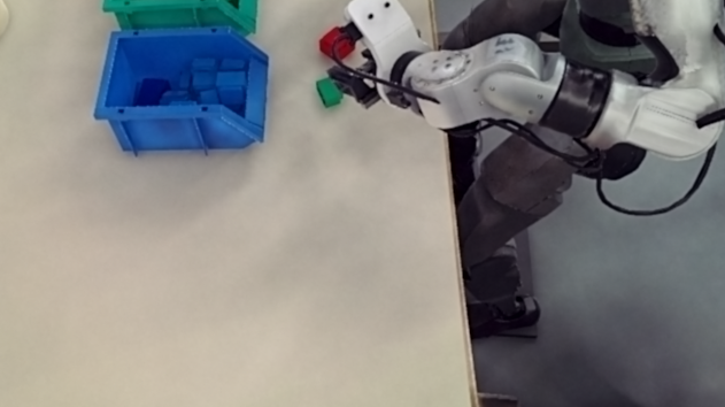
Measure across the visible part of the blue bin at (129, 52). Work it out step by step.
Actual span ≈ 18.5 cm
Edge pixels: (97, 93), (267, 90)
Span in pixels = √((267 - 97)² + (93 - 90)²) = 170 px
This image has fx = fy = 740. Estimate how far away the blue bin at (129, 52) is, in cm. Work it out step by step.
Distance from the camera = focal length × actual span / span in pixels = 740 × 18.5 / 170 = 80.5 cm
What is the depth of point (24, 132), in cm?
88.0
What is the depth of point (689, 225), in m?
1.541
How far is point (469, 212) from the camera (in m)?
1.060
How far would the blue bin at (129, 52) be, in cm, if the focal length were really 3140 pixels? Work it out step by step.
Distance from the camera = focal length × actual span / span in pixels = 3140 × 18.5 / 170 = 341.7 cm
